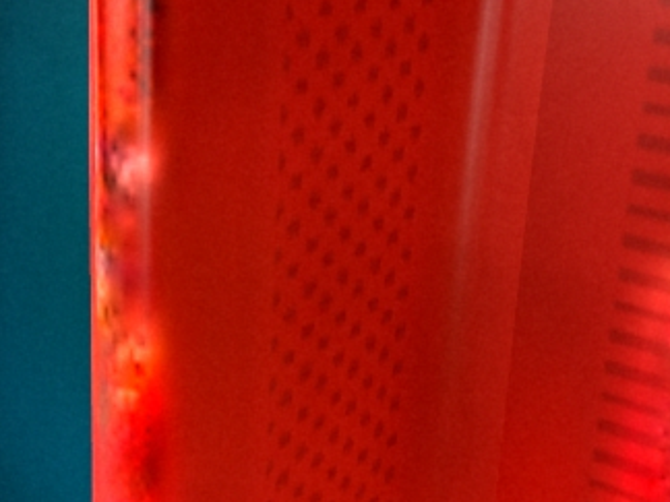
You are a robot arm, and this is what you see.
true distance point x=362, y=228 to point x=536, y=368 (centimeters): 4.5
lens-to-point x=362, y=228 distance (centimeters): 20.7
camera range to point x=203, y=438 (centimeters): 18.7
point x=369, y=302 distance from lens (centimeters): 21.3
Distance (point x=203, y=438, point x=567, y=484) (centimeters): 7.5
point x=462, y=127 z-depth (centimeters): 22.2
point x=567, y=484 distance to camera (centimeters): 23.0
